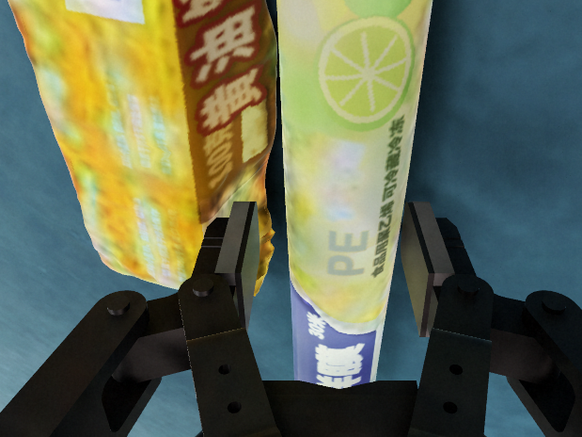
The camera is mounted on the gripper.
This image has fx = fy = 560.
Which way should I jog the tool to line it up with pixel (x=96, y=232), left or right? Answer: left
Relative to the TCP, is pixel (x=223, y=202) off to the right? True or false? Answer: False
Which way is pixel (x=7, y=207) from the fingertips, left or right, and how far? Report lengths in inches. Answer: left 6.4
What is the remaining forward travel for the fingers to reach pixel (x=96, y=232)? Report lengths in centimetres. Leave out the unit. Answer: 1.8
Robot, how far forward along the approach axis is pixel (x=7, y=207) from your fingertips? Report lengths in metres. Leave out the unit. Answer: 0.101
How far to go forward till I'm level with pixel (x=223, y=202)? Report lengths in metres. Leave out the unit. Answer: 0.009
